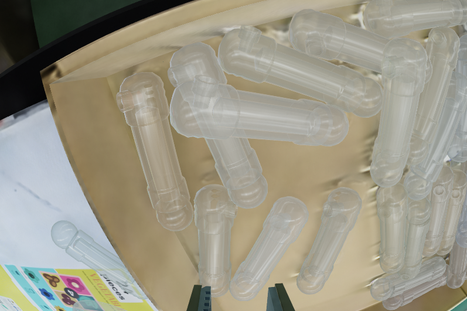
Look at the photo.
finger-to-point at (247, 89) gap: 4.4 inches
